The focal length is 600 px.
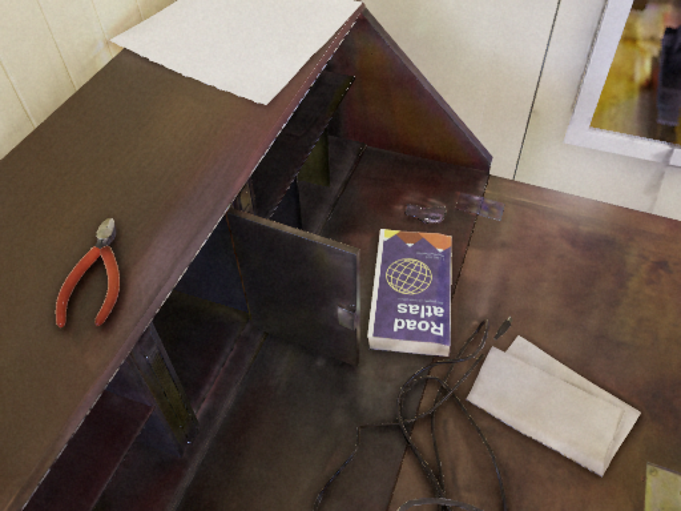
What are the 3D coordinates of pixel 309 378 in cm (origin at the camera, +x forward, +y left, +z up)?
(76.8, 4.0, -15.7)

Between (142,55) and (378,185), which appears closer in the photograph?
(142,55)

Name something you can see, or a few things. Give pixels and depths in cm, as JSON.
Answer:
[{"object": "clear wrapper", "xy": [418, 213], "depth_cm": 94.7}, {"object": "purple book", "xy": [420, 313], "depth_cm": 79.4}, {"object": "small cabinet door", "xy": [283, 261], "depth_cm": 66.6}, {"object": "folded paper", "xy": [572, 422], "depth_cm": 72.0}, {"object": "black cable", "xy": [402, 425], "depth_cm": 71.0}]

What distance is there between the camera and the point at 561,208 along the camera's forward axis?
961 millimetres

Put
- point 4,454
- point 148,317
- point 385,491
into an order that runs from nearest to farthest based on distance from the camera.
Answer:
1. point 4,454
2. point 148,317
3. point 385,491

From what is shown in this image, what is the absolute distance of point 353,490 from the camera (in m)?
0.68

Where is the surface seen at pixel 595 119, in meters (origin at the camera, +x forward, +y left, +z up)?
(1.364, -0.577, 0.309)

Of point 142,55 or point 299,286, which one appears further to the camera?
point 142,55

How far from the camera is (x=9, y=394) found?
18.93 inches

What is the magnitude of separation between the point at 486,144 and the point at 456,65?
0.757 feet

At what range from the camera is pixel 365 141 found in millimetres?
1061

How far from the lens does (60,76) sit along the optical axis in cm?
76.0

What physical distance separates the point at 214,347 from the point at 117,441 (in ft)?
0.74

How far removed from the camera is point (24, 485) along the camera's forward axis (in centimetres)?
43.4

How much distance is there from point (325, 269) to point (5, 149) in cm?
40.7

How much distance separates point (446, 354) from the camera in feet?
2.56

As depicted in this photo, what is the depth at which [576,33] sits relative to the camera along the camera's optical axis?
1.25 m

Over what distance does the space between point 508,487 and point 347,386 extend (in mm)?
220
